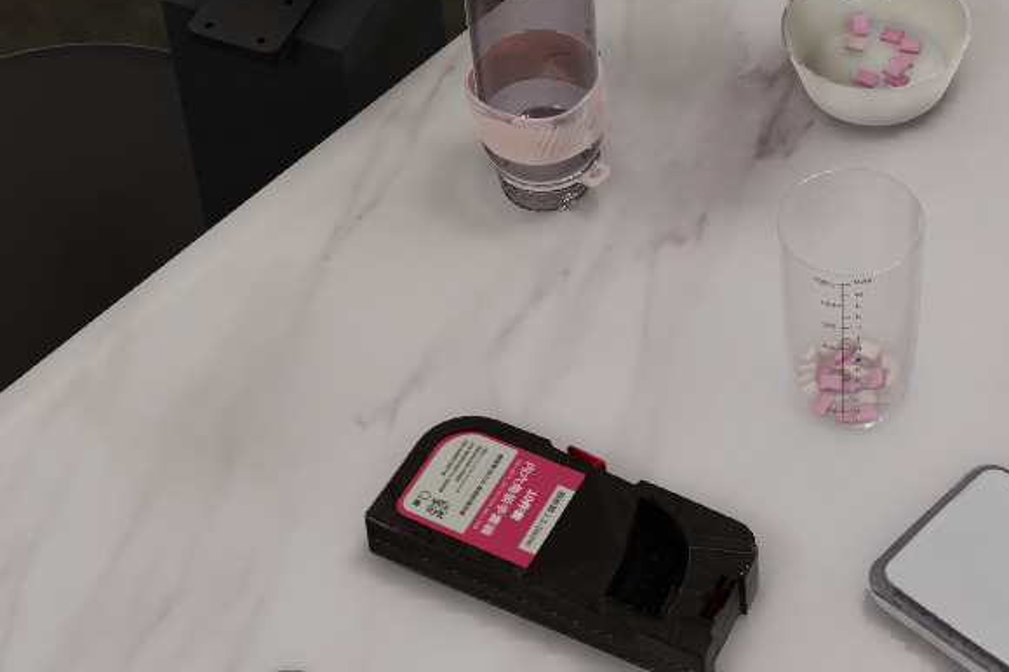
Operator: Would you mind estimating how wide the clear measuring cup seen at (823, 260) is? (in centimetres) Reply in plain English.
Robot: Roughly 8 cm.
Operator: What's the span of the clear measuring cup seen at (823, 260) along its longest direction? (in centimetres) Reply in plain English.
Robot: I'd guess 16 cm.
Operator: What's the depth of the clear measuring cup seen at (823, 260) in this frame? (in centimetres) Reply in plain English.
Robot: About 203 cm from the camera.
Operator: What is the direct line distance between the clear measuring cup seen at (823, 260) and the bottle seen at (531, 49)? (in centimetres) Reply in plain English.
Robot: That's roughly 22 cm.
